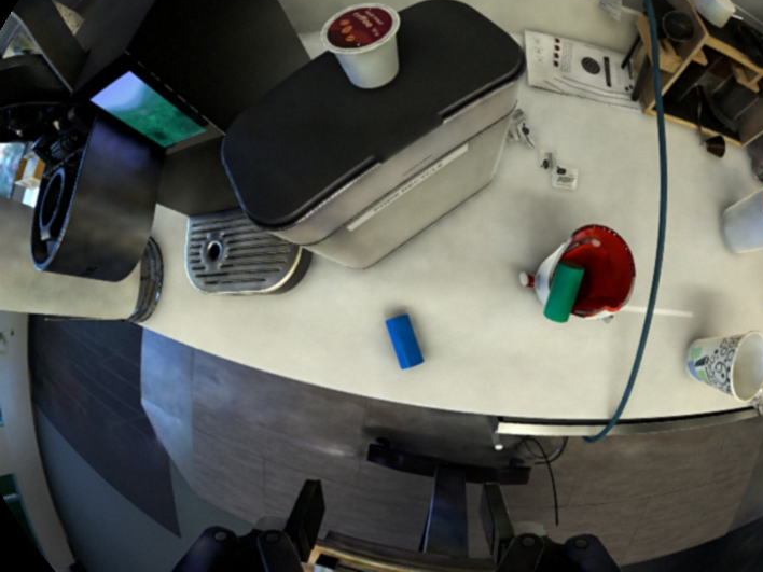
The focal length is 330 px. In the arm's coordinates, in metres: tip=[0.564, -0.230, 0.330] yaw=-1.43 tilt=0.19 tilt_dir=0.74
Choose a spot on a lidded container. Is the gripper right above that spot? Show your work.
Lidded container: pixel (438, 139)
Spot straight below the gripper: (432, 382)
Error right in the picture ≈ 0.016 m
Error up in the picture ≈ 0.206 m
Picture right, in the arm's axes = (cos(yaw), sin(yaw)) = (cos(-1.43), sin(-1.43)) = (0.140, -0.990)
Picture up, in the arm's axes = (-sin(yaw), cos(yaw)) = (0.990, 0.140)
Move = error right * picture right + error up * picture up = 0.016 * (0.140, -0.990) + 0.206 * (0.990, 0.140) = (0.206, 0.013) m
New position = tip + move = (0.564, -0.230) + (0.206, 0.013) = (0.770, -0.217) m
Distance to move = sqrt(0.206^2 + 0.013^2) = 0.206 m
Lined up (within 0.02 m)? 0.206 >= 0.02, so no
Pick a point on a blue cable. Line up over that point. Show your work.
Blue cable: pixel (661, 111)
Spot straight below the gripper: (432, 382)
Error right in the picture ≈ 0.256 m
Error up in the picture ≈ 0.283 m
Picture right, in the arm's axes = (cos(yaw), sin(yaw)) = (cos(-1.43), sin(-1.43)) = (0.140, -0.990)
Picture up, in the arm's axes = (-sin(yaw), cos(yaw)) = (0.990, 0.140)
Move = error right * picture right + error up * picture up = 0.256 * (0.140, -0.990) + 0.283 * (0.990, 0.140) = (0.316, -0.214) m
New position = tip + move = (0.564, -0.230) + (0.316, -0.214) = (0.880, -0.444) m
Distance to move = sqrt(0.316^2 + (-0.214)^2) = 0.382 m
Lined up before the move (within 0.02 m)? 0.382 >= 0.02, so no
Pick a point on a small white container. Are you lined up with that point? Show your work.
Small white container: pixel (376, 65)
Spot straight below the gripper: (432, 382)
Error right in the picture ≈ -0.021 m
Error up in the picture ≈ 0.239 m
Picture right, in the arm's axes = (cos(yaw), sin(yaw)) = (cos(-1.43), sin(-1.43)) = (0.140, -0.990)
Picture up, in the arm's axes = (-sin(yaw), cos(yaw)) = (0.990, 0.140)
Move = error right * picture right + error up * picture up = -0.021 * (0.140, -0.990) + 0.239 * (0.990, 0.140) = (0.234, 0.054) m
New position = tip + move = (0.564, -0.230) + (0.234, 0.054) = (0.798, -0.176) m
Distance to move = sqrt(0.234^2 + 0.054^2) = 0.240 m
Lined up (within 0.02 m)? 0.240 >= 0.02, so no
